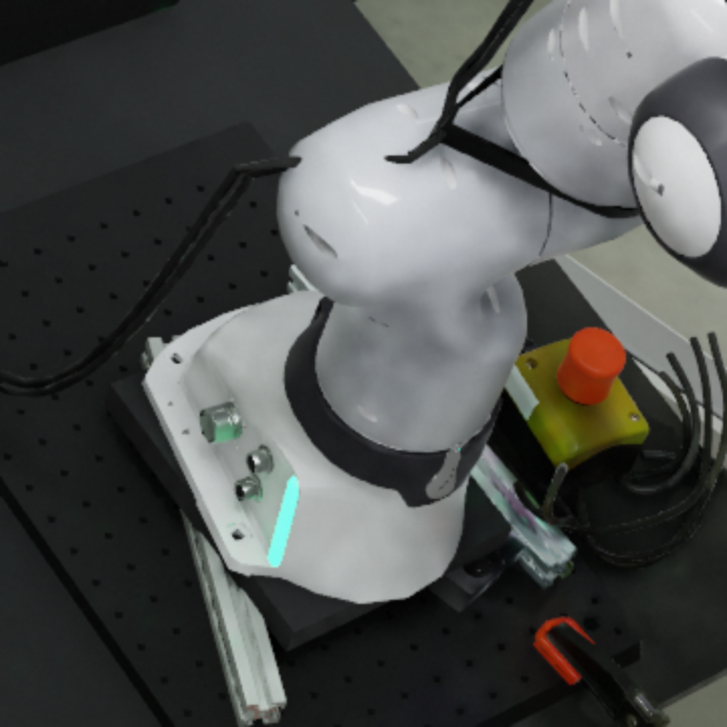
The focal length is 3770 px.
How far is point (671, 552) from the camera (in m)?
2.426
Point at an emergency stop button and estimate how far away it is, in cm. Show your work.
Position in the image: (602, 362)
Opposite edges: (573, 401), (608, 331)
Span in pixels = √((608 - 573)² + (401 - 331)²) = 78 px
Physical span ≈ 5.0 cm
Depth = focal length · physical span / span in pixels = 3770 · 5.0 / 78 = 241.7 cm
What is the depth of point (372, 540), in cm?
225.4
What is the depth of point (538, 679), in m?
2.348
